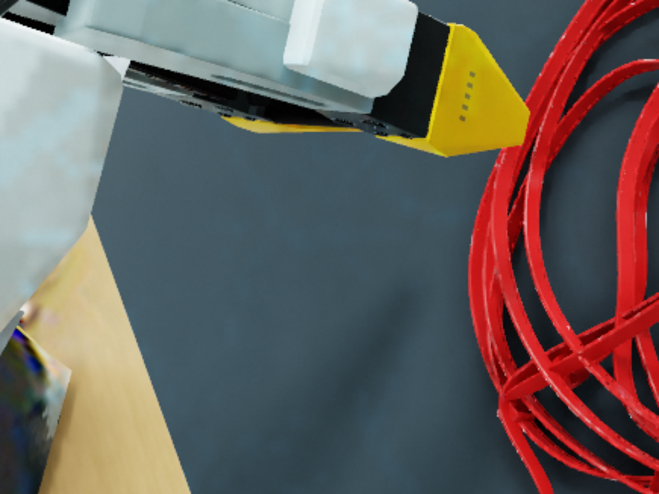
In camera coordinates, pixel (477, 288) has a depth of 34.6 cm.
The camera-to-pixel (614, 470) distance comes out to 29.2 cm.
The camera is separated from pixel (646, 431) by 28.6 cm.
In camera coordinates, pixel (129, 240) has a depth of 47.9 cm.
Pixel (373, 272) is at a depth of 38.3 cm.
